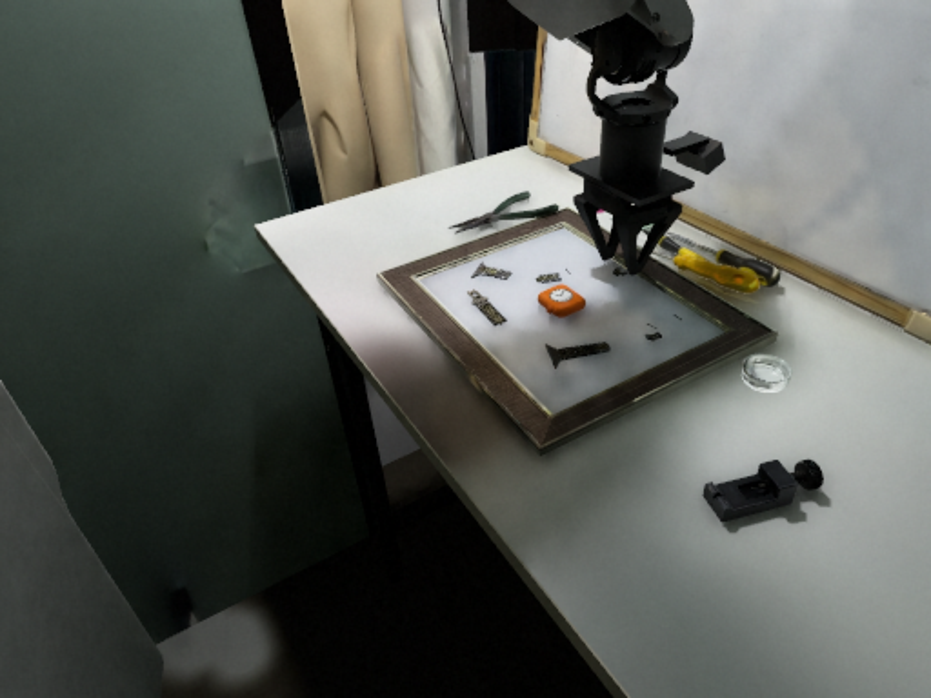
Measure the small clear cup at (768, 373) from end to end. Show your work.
Physical size ≈ 4.2 cm
Edge pixels: (741, 373), (792, 373)
Apparent size = 792 − 741 = 51 px
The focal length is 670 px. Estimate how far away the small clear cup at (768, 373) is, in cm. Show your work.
Distance from the camera = focal length × physical size ÷ apparent size = 670 × 4.2 ÷ 51 = 55.2 cm
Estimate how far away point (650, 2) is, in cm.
50.2
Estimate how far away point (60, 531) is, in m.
0.25
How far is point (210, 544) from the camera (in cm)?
115.1
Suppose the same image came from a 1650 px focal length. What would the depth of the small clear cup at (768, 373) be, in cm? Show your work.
Distance from the camera = focal length × physical size ÷ apparent size = 1650 × 4.2 ÷ 51 = 135.9 cm
